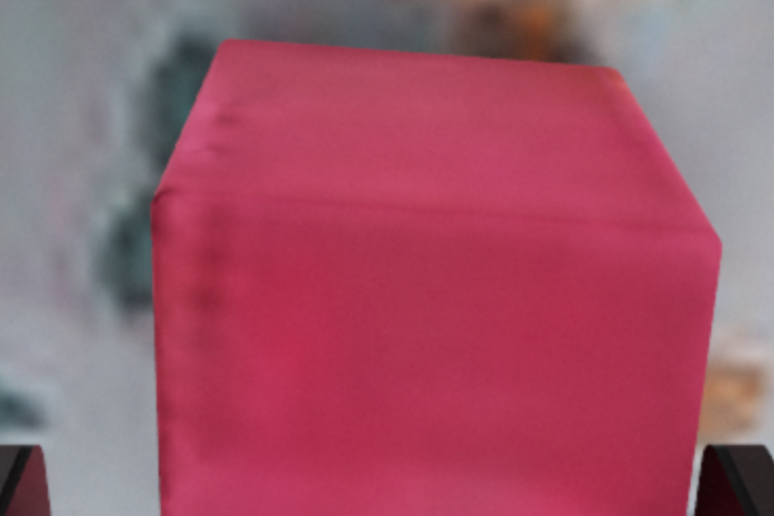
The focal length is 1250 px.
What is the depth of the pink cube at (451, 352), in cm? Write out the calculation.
Actual size: about 6.9 cm
Endpoints: (154, 339), (707, 364)
Size in the image = sqrt((707 - 154)^2 + (364 - 339)^2) = 554 px
Depth = focal length * actual size / size in the image = 1250 * 6.9 / 554 = 15.6 cm
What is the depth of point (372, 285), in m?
0.15
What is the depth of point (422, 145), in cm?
17.1
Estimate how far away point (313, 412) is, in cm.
16.0
